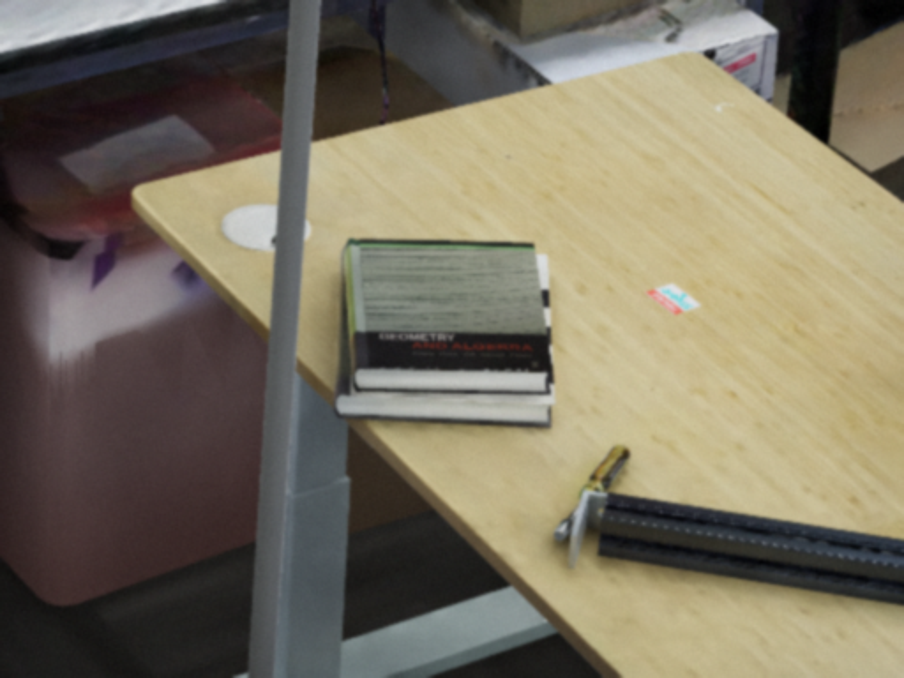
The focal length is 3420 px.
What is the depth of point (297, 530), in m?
3.999
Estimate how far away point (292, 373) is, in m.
2.897
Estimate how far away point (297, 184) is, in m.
2.793
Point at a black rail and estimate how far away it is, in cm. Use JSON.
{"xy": [737, 541], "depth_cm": 318.7}
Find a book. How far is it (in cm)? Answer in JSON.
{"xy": [481, 408], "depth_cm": 339.5}
